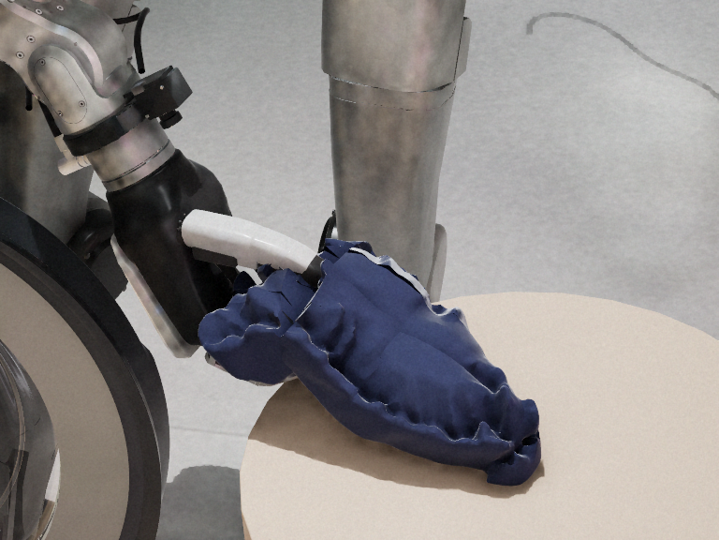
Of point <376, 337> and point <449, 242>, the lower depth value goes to point <376, 337>.
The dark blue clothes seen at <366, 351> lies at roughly 112.1 cm from the camera.
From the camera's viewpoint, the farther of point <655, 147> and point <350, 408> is point <655, 147>.
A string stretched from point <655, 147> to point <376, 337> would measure 119.4 cm.
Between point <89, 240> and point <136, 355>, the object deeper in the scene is point <89, 240>.
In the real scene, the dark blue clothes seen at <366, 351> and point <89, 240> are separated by 42.7 cm, point to point.
